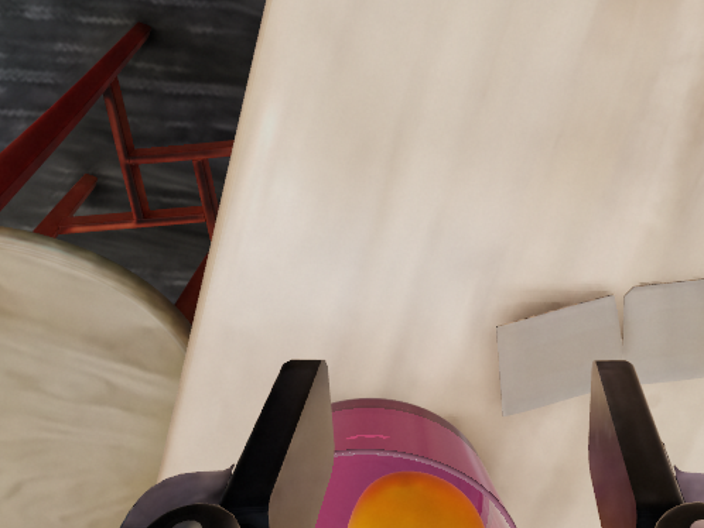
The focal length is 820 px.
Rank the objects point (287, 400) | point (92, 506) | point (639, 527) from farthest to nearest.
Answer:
point (92, 506) → point (287, 400) → point (639, 527)

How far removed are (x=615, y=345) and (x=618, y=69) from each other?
111 millimetres

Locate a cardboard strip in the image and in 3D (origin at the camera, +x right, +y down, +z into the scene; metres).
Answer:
(691, 345), at (0.135, 0.033, 0.315)

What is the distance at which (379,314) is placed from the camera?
0.318 meters

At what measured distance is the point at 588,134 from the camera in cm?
27.8

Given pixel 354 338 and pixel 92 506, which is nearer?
pixel 354 338

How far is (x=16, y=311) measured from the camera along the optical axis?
0.700m

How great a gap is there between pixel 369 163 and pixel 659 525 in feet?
0.679

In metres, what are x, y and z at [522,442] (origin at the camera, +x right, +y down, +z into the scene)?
(0.072, 0.074, 0.344)

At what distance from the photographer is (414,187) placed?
292 millimetres

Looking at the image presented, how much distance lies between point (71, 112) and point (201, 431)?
722mm

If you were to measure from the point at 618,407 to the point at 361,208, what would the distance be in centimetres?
18.6

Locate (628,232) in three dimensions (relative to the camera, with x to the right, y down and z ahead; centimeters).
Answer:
(10.3, -1.1, 29.5)

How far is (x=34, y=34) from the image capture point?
51.35 inches

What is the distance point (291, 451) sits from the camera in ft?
0.395

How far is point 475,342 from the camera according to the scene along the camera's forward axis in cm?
32.2

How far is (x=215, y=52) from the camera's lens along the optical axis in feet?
4.248

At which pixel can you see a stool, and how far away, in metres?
(78, 356), 0.718 metres
